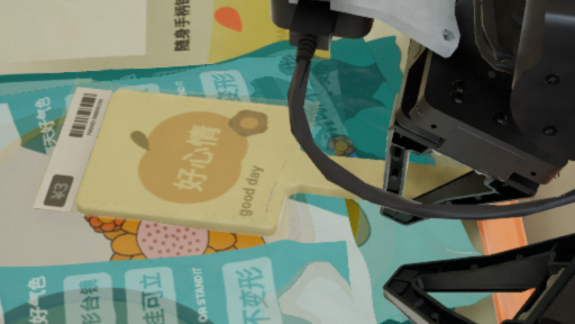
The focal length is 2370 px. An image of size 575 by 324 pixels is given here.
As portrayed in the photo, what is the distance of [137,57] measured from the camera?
1129 mm

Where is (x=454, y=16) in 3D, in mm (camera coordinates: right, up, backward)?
(66, 58, -940)

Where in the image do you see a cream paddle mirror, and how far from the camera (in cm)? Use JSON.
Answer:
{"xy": [117, 165], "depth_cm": 105.2}

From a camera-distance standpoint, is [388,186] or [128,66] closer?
[388,186]

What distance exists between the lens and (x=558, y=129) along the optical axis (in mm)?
846

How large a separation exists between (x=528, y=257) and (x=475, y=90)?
12.5 cm

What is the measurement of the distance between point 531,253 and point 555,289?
35 mm

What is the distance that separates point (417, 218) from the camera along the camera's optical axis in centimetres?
101.4

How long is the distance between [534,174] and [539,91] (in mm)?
108

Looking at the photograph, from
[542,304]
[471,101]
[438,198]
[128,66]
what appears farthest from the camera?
[128,66]

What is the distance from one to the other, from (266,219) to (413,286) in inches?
7.46

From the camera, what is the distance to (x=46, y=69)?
3.700 ft

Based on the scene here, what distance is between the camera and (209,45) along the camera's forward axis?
113.1 centimetres

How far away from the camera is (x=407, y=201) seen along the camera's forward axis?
86.3 cm

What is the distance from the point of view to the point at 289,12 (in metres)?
0.953

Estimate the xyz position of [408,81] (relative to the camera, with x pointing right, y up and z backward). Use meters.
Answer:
(0.049, 0.032, -0.951)

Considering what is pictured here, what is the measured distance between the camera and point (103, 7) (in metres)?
1.151

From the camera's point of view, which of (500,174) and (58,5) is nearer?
(500,174)
